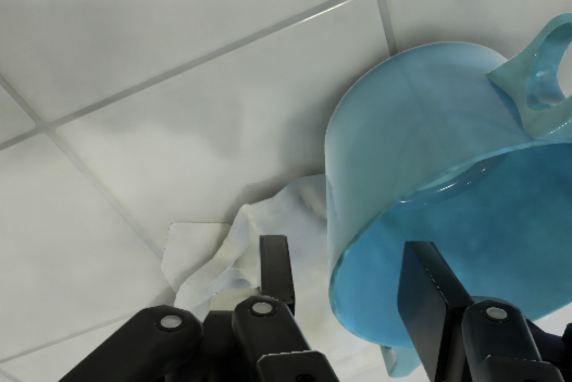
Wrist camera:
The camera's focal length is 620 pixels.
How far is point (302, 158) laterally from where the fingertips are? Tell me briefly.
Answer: Should be 5 mm to the left.
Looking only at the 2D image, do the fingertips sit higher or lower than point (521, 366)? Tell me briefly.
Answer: The fingertips are higher in the 2D image.
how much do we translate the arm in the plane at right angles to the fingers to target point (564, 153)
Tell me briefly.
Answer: Just 79 mm to the right and 21 mm up.
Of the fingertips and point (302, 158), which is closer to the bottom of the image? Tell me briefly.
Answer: The fingertips are closer to the bottom edge than point (302, 158).
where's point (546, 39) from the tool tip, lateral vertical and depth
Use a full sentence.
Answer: Shift 49 mm to the right, 61 mm up and 7 mm forward.
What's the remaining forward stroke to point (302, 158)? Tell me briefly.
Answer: Still 65 mm.
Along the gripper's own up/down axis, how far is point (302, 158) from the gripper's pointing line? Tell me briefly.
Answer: 13 mm up.
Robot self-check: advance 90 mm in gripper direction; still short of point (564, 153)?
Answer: nope
